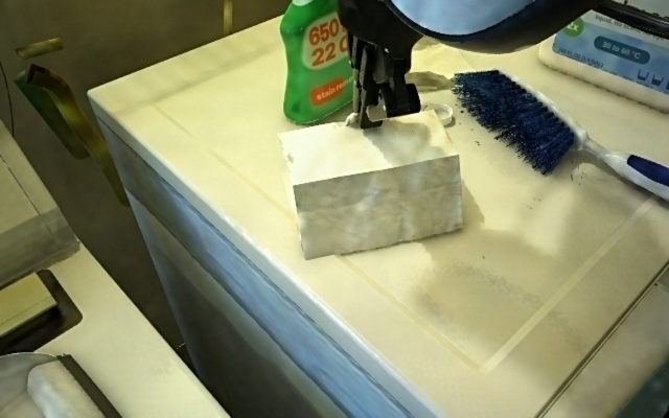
Query: Tell me how far into the scene the white paper towel at (404, 199) sits, measured from the camera. Answer in millimetres.
Result: 482mm
Query: Tell me how far into the scene pixel (79, 110) sits, measured from the camera. Answer in millimetres.
Result: 862mm
Query: Tell me how far into the scene pixel (222, 320) sits, measured from the camera. Answer in millimetres.
Result: 741mm
Query: Tell me how far into the scene pixel (95, 407) sits, measured from the camera. Answer in millimetres.
Result: 465mm
